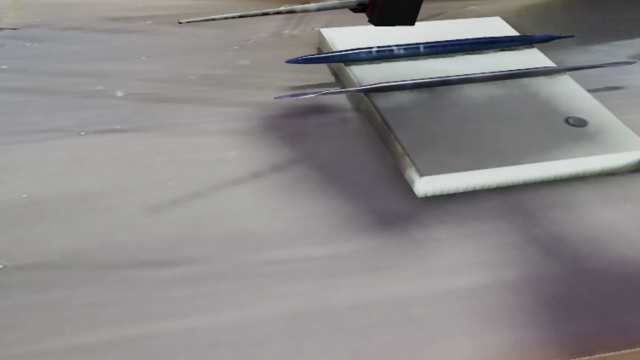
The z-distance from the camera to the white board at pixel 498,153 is 31.6 centimetres.
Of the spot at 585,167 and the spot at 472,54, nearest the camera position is the spot at 585,167.
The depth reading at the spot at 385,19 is 30.3 centimetres.
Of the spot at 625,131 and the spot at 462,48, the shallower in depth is the spot at 625,131.
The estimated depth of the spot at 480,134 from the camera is 32.8 centimetres.
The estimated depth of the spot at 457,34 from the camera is 41.6 centimetres.
